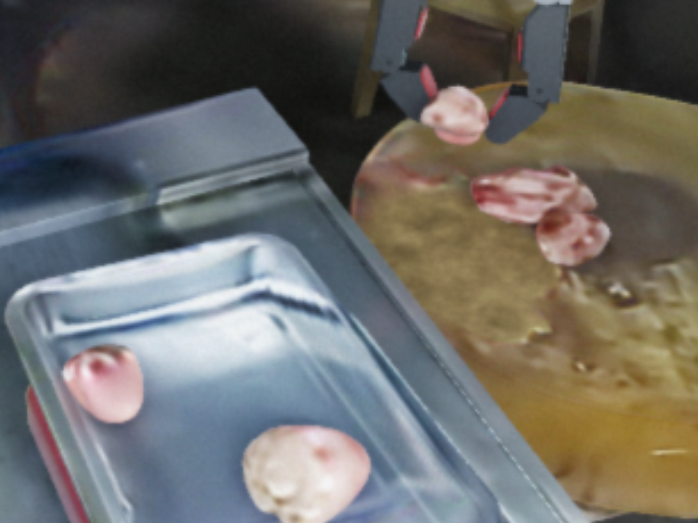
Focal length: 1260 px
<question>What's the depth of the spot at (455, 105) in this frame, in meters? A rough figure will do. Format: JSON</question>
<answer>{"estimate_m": 1.2}</answer>
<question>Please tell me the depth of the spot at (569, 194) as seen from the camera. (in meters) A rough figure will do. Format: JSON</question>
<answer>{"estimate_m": 1.4}</answer>
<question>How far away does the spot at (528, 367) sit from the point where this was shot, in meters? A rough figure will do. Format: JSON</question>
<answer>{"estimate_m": 1.3}</answer>
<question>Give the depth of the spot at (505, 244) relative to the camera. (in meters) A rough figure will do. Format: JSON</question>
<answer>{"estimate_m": 1.4}</answer>
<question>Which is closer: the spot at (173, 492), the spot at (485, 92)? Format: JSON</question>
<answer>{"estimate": "spot at (173, 492)"}</answer>
